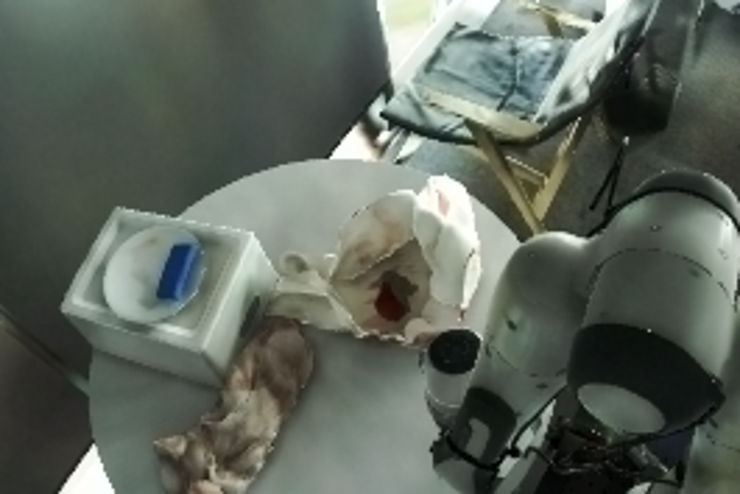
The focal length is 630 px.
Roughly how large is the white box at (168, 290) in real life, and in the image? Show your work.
Actual size ~ 32.0 cm
Edges: (144, 365), (192, 220)
Size in pixels = sqrt((192 - 144)**2 + (365 - 220)**2) = 153 px
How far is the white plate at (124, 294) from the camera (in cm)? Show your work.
Actual size ~ 22.1 cm
Edges: (116, 312), (192, 235)
Size in pixels = sqrt((192 - 116)**2 + (312 - 235)**2) = 108 px
Depth = focal length * actual size / size in pixels = 630 * 22.1 / 108 = 128.9 cm
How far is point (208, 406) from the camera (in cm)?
122.1
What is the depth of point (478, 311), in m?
1.253
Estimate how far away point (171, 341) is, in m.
1.133
